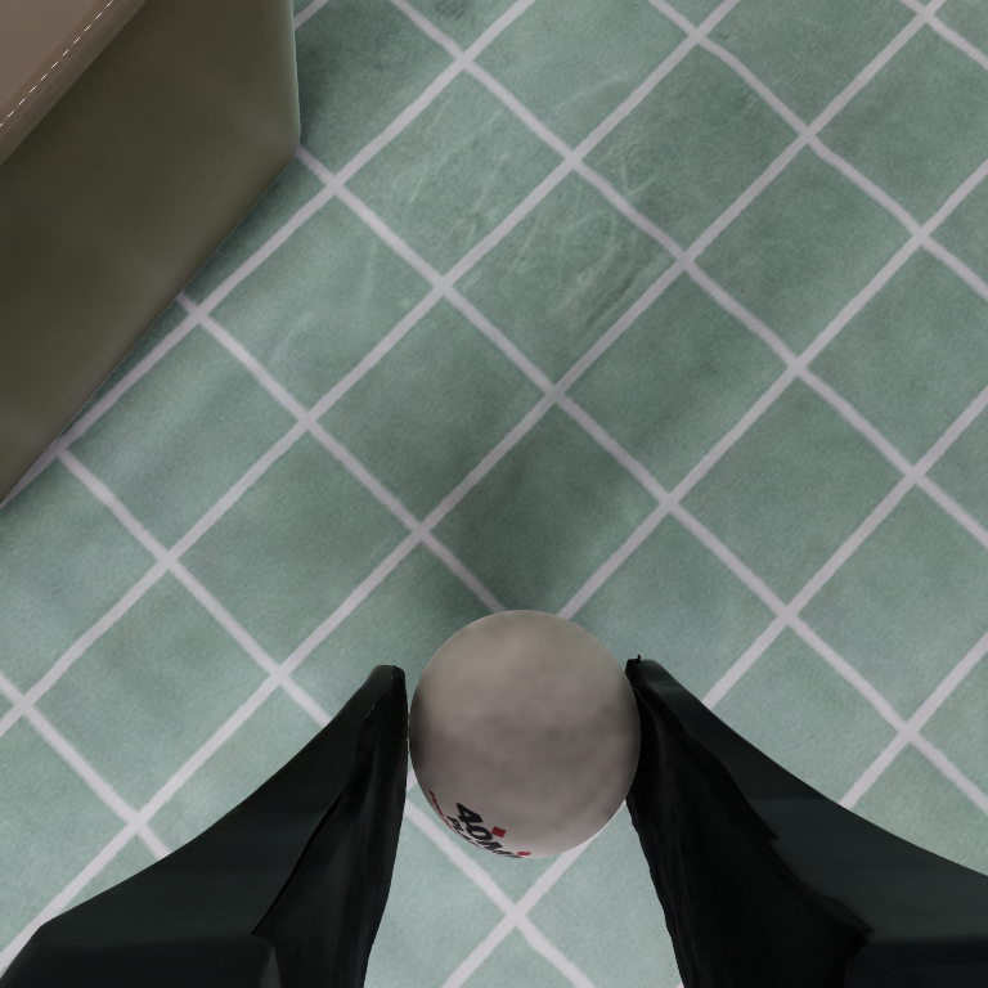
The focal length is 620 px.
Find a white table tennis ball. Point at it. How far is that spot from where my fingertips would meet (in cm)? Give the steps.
Where the fingertips would meet: at (521, 702), depth ~ 11.6 cm
White table tennis ball: at (530, 786), depth ~ 8.9 cm
Ahead = object depth - fingertip depth = 8.9 - 11.6 = -2.7 cm
Right of the fingertips ~ 0.0 cm
Down from the fingertips ~ 0.3 cm
Distance = sqrt(ahead**2 + right**2 + down**2) = sqrt((-2.7)**2 + 0.0**2 + 0.3**2) = 2.7 cm
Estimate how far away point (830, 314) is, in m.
0.158
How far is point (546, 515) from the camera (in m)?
0.152
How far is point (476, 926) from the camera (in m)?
0.145
